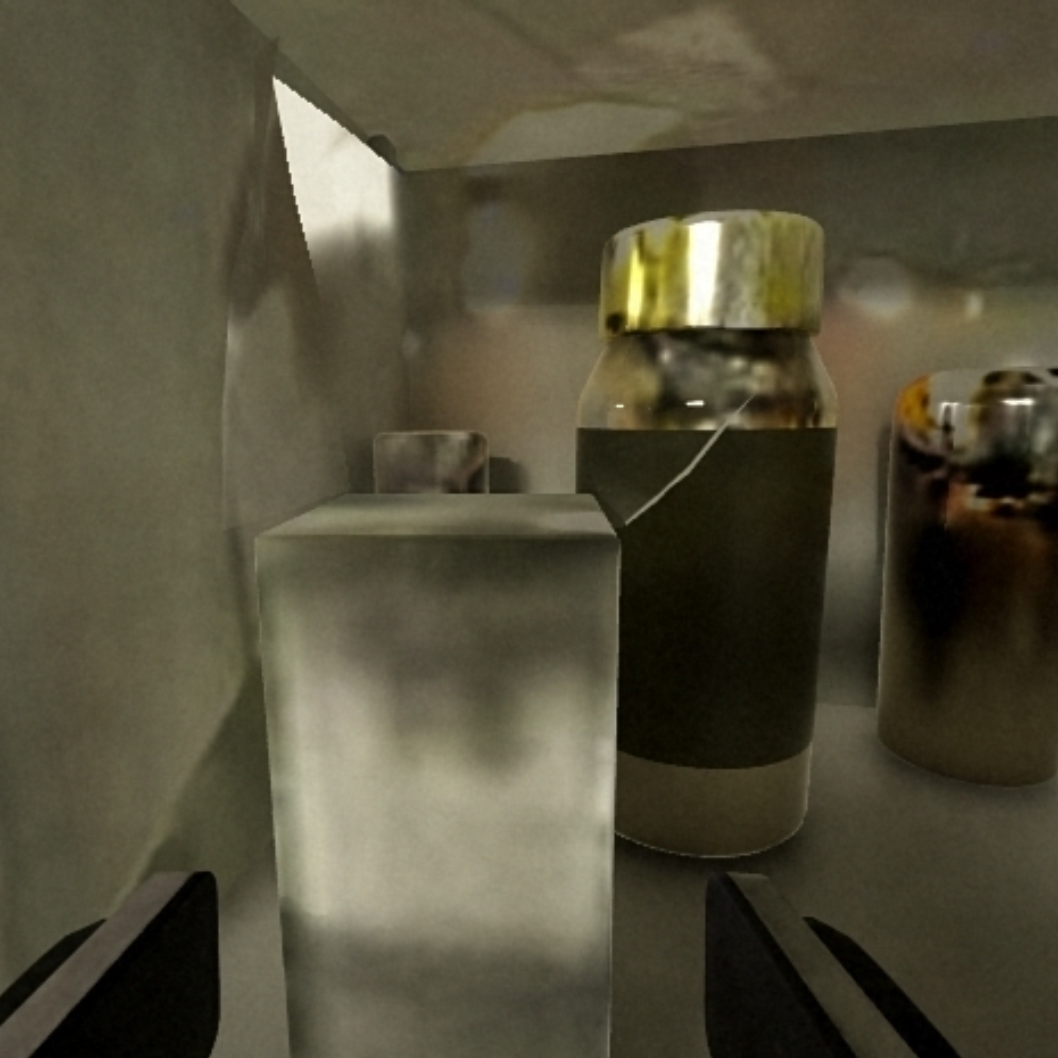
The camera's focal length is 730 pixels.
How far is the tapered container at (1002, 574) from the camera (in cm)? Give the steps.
Physical span ≈ 14.1 cm
Edges: (958, 780), (1022, 366)
Apparent span = sqrt((1022 - 958)^2 + (780 - 366)^2) = 419 px
Distance = focal length * physical span / apparent span = 730 * 14.1 / 419 = 24.6 cm
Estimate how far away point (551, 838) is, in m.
0.082
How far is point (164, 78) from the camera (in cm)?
16.7
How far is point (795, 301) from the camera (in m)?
0.193
